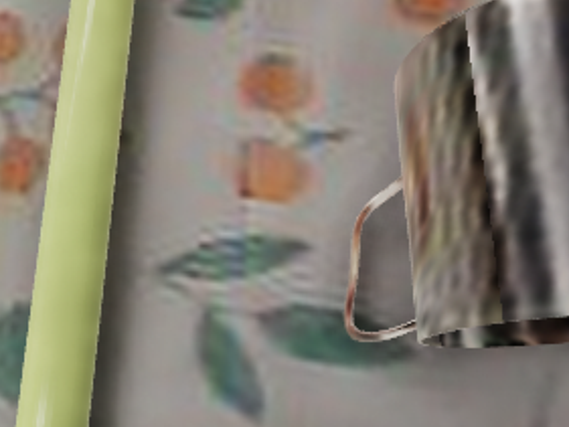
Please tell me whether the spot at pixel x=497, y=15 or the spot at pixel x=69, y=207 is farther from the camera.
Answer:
Looks like the spot at pixel x=69, y=207.
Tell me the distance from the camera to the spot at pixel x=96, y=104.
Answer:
About 19.1 cm.
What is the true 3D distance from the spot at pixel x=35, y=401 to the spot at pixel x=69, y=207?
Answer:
It comes to 5.4 cm.
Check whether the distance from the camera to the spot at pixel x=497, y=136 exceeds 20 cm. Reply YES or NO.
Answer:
NO.
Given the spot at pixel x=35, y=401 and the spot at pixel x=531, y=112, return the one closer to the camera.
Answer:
I'd say the spot at pixel x=531, y=112.
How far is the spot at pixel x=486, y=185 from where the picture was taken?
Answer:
I'd estimate 14.2 cm.
